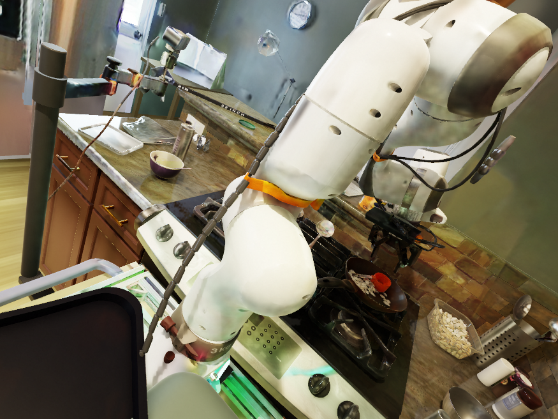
I need to know if the spot at 511,163 is closer than 60 inches to the camera. (Y/N) Y
For this photo, is the spot at 304,394 or the spot at 277,127 closer to the camera? The spot at 277,127 is closer.
i need the depth for the stove grate at 395,333
(Unit: inches) Roughly 33.1 inches.
Which is closer to where the photo was taken from, the spot at 191,310 or the spot at 294,225? The spot at 294,225.
What's the distance to the spot at 507,17 from the camera position? (Unit: inches) It's about 12.8 inches away.
What distance is the spot at 393,210 from the camera at? (Unit: inches) I'd estimate 32.9 inches.
need distance the spot at 507,17 to the stove grate at 395,333
(Unit: inches) Estimated: 29.1 inches.
